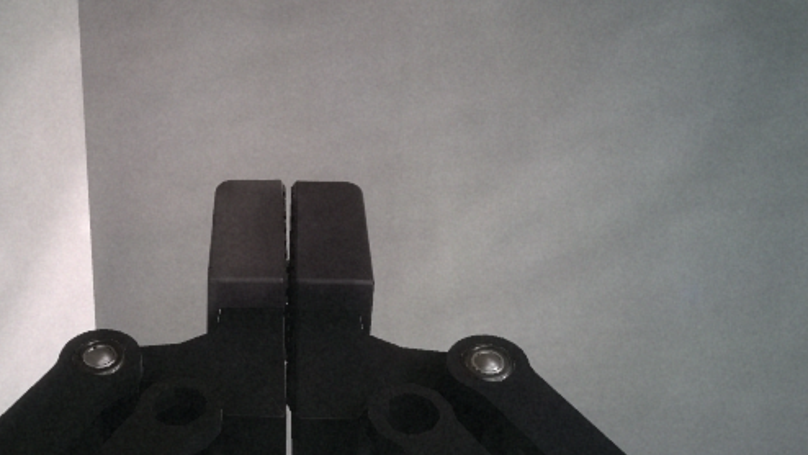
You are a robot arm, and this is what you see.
how far sideways is pixel x=409, y=279 from the tool tip
(in mm) Something like 48 millimetres to the right.
Report the distance pixel x=409, y=279 lies ahead of the fingertips along the gripper's heading. (in mm) 254 millimetres or so.
